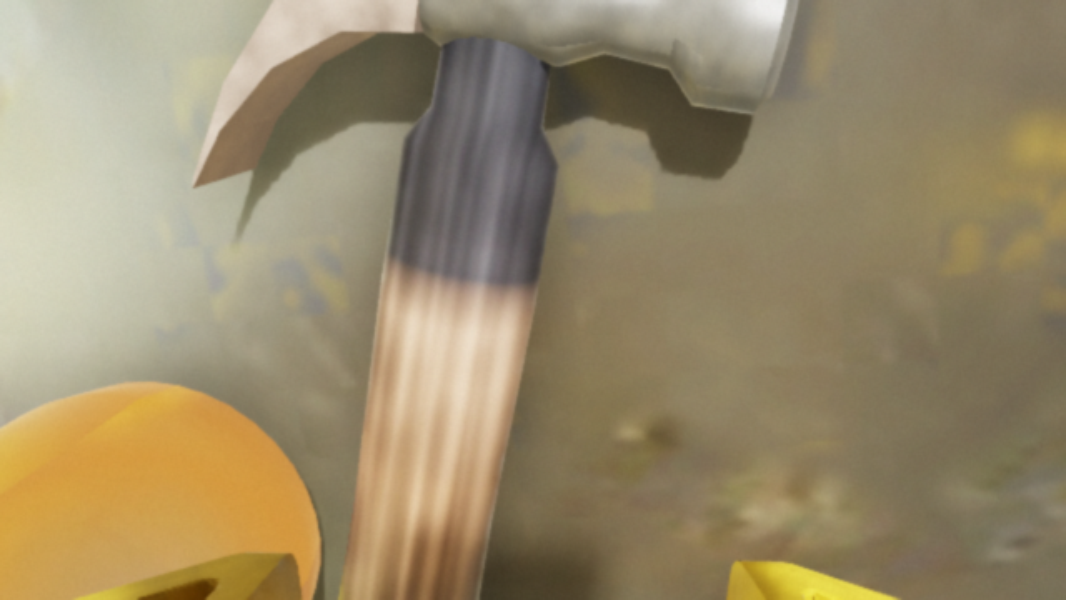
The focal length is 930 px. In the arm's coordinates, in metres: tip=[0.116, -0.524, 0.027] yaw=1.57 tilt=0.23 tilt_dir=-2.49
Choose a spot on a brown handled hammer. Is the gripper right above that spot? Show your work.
Brown handled hammer: pixel (498, 207)
Spot straight below the gripper: (597, 323)
Offset right in the image ≈ -0.015 m
Offset up in the image ≈ 0.027 m
Image right, in the arm's axes = (cos(yaw), sin(yaw)) = (cos(1.57), sin(1.57)) = (0.001, 1.000)
Image up, in the arm's axes = (-sin(yaw), cos(yaw)) = (-1.000, 0.001)
Move = offset right · image right + offset up · image up = -0.015 · (0.001, 1.000) + 0.027 · (-1.000, 0.001) = (-0.027, -0.015) m
Goal = tip + move = (0.116, -0.524) + (-0.027, -0.015) = (0.089, -0.539) m
Distance to move = √((-0.027)² + (-0.015)²) = 0.031 m
Lined up (within 0.02 m)? 0.031 ≥ 0.02, so no
